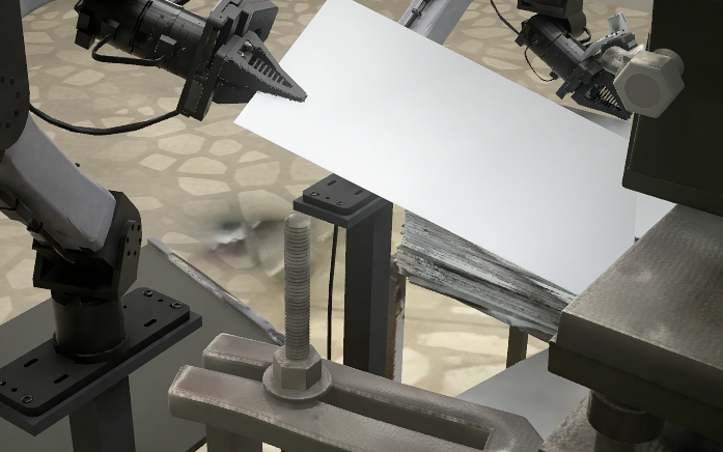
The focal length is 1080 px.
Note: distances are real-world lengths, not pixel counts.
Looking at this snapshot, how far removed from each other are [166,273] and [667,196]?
3.754ft

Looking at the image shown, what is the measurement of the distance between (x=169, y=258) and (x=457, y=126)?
811 millimetres

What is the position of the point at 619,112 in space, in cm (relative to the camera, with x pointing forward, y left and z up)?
(162.4, -38.6, 17.0)

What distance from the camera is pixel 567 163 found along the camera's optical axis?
3.525ft

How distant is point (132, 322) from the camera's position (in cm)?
102.8

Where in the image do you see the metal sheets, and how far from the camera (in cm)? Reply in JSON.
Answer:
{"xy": [522, 319], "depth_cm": 144.1}

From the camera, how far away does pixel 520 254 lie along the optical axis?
91.4cm

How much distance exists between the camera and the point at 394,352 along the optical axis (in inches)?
64.75

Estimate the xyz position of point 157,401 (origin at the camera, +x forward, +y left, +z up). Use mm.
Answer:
(1411, 267, -230)

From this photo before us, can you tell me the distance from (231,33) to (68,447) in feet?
2.072

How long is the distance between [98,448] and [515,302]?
0.624 m

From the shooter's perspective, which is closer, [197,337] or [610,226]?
[610,226]

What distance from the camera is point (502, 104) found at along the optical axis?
3.663 ft

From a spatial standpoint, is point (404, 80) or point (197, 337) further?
point (197, 337)

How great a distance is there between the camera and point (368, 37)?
3.643ft

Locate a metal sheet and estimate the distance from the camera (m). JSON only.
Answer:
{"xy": [507, 150], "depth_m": 1.044}

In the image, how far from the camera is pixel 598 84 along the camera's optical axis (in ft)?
5.286

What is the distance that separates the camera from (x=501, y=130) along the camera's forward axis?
1.072 metres

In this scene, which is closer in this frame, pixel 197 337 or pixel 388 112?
pixel 388 112
